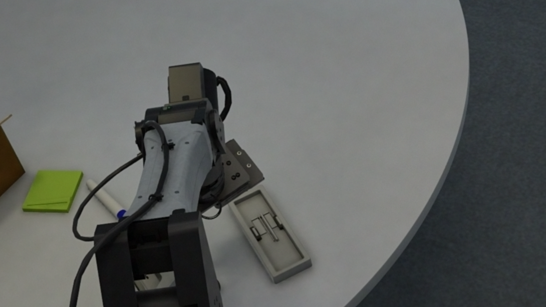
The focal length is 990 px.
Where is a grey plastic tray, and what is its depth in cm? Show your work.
Pixel: (255, 218)
Edge pixels: (251, 245), (287, 223)
Apparent span = √((287 − 251)² + (245 − 223)²) = 42 px
True span ≈ 6.0 cm
Depth = focal length × true span ÷ apparent span = 990 × 6.0 ÷ 42 = 141.4 cm
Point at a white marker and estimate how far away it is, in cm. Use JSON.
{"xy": [113, 205], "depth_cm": 146.7}
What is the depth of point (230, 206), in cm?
142.5
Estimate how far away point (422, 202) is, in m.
1.394
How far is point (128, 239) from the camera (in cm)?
85.9
